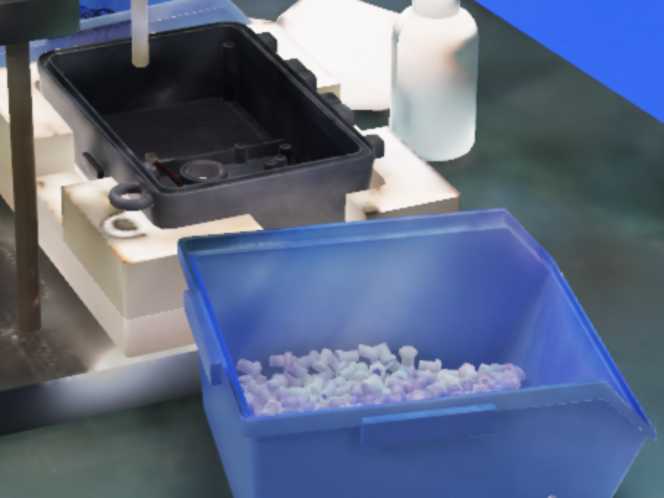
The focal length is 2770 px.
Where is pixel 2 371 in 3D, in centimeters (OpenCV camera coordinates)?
(-11.8, 4.4, 99.5)

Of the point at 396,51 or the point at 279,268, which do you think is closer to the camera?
the point at 279,268

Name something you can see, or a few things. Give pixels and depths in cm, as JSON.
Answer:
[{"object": "white glue bottle", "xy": [439, 125], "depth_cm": 117.8}]

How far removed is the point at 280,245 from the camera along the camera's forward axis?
0.991 m

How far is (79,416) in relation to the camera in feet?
3.286

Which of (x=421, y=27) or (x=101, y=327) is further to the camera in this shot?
(x=421, y=27)

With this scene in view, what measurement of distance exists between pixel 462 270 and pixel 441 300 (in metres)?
0.014

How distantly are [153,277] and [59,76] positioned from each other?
139mm

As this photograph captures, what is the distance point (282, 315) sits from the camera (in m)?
1.001

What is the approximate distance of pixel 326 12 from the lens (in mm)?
1282

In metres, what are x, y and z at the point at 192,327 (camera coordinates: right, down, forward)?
(-0.047, 0.027, 0.939)

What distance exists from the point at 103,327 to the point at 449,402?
0.180 metres

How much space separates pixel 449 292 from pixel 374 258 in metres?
0.032

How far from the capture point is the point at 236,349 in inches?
39.48

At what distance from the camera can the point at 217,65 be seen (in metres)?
1.147

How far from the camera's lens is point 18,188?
3.253ft

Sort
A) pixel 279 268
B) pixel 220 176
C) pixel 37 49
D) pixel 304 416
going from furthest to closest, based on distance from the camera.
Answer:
1. pixel 37 49
2. pixel 220 176
3. pixel 279 268
4. pixel 304 416

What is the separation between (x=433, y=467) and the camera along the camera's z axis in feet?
2.977
